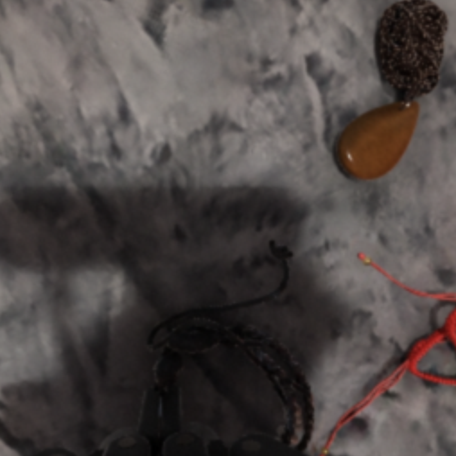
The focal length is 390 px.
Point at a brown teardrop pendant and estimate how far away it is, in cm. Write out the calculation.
Location: (381, 137)
Opposite edges: (363, 179), (427, 0)
Size in the image = √((427 - 363)² + (179 - 0)²) = 190 px
Physical size ≈ 7.1 cm
Distance = focal length · physical size / size in the image = 390 · 7.1 / 190 = 14.6 cm
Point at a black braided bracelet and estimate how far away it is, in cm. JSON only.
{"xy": [291, 426], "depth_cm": 13.9}
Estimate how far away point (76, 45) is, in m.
0.155
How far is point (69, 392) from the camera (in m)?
0.169
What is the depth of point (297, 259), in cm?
16.7
